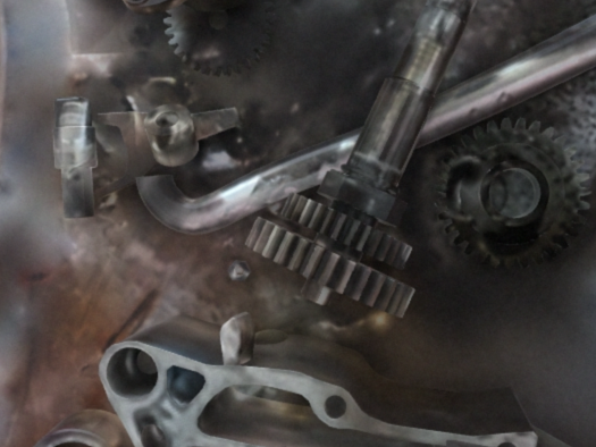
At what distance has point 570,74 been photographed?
0.302 m

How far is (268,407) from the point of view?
31.6 centimetres

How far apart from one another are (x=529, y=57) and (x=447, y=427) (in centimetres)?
13.4

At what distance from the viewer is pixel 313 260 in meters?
0.269

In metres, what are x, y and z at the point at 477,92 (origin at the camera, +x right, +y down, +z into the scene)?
(0.065, -0.048, 0.303)

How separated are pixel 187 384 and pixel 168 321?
43 mm

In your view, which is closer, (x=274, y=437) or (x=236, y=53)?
(x=274, y=437)

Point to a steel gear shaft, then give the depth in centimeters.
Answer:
(429, 45), 29.1 centimeters

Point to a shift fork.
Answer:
[177,140]

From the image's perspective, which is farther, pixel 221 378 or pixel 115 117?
pixel 115 117

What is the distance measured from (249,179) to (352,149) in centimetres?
4.1

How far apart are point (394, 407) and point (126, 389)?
0.303 feet

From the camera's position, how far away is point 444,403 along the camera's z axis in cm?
30.4

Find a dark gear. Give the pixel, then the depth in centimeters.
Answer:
[470, 192], 31.5 centimeters

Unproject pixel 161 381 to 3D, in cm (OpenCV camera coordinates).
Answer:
(-4.5, 5.3, 27.6)

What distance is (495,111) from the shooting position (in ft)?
1.008

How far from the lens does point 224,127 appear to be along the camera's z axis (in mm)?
325

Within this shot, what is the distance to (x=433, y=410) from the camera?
0.955 feet

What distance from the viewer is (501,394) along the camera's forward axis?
31.0cm

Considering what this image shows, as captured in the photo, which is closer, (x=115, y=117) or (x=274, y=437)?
(x=274, y=437)
